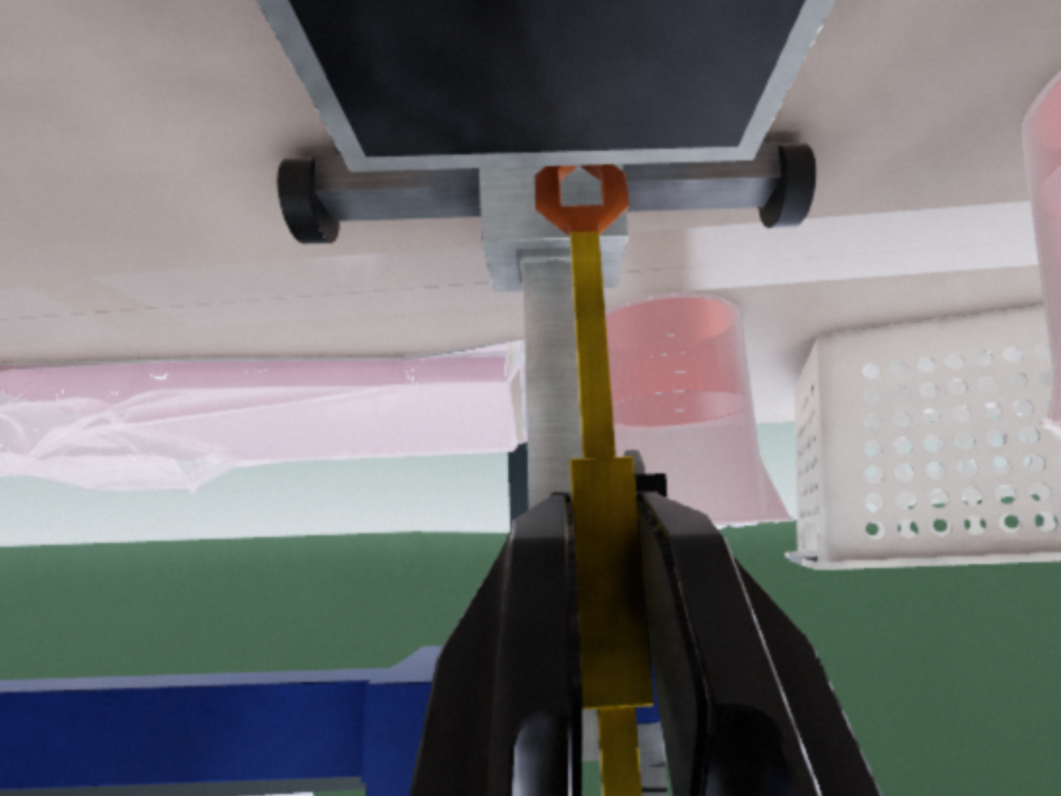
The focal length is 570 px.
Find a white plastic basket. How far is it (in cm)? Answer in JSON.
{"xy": [833, 518], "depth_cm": 33.1}
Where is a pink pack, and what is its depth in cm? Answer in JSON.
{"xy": [430, 408], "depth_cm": 42.2}
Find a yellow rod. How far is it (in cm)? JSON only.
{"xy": [600, 495], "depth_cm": 9.7}
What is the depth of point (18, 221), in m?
0.199
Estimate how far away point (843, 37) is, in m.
0.143
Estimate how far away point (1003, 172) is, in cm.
20.2
